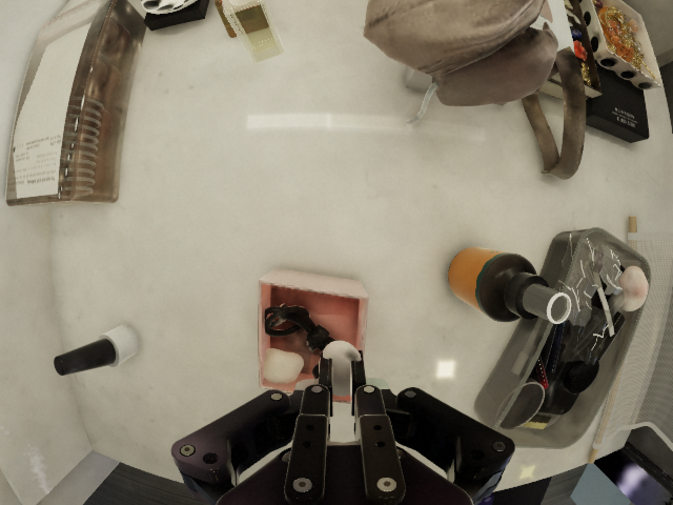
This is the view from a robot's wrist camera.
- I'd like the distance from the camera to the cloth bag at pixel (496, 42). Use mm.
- 118mm
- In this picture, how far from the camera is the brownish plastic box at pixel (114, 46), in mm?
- 190mm
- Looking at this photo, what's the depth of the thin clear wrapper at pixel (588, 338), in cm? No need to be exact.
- 22cm
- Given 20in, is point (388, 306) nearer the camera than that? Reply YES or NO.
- YES
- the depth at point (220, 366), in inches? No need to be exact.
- 11in
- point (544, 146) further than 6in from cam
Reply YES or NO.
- YES
